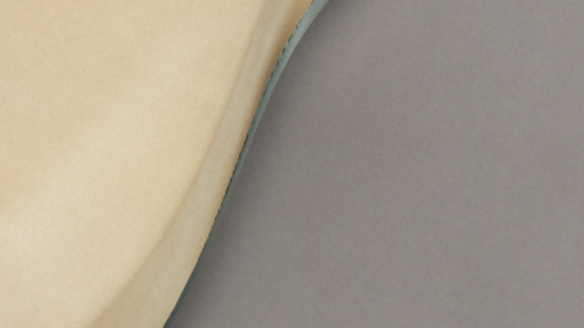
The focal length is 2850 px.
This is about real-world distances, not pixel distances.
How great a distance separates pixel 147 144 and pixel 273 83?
4.4 centimetres

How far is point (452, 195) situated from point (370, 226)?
1.2cm

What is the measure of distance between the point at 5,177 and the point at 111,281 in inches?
0.75

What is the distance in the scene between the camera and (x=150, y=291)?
340mm

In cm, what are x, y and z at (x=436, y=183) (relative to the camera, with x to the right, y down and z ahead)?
(1.9, 0.3, 37.7)

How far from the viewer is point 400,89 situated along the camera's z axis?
15.20 inches

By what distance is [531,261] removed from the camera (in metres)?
0.37

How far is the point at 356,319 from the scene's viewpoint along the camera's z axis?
0.36 metres

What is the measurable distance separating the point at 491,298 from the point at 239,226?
3.4cm

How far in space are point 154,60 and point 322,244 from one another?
0.121ft

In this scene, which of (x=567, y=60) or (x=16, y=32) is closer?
(x=16, y=32)

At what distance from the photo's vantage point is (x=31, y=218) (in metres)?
0.33

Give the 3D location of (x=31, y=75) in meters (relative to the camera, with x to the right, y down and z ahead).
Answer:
(-0.032, -0.011, 0.346)

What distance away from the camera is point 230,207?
371 mm

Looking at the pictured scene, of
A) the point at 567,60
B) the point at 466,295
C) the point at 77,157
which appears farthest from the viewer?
the point at 567,60

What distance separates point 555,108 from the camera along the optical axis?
1.267 ft

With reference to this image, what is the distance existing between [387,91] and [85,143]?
0.06 meters

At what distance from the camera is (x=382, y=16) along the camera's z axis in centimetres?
39.4

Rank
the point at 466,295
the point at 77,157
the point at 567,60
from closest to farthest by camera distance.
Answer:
1. the point at 77,157
2. the point at 466,295
3. the point at 567,60

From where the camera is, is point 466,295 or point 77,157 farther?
point 466,295

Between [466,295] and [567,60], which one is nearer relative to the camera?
[466,295]

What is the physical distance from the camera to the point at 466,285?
0.37 metres

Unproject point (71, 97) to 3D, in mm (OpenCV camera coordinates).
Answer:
(-27, -8, 344)
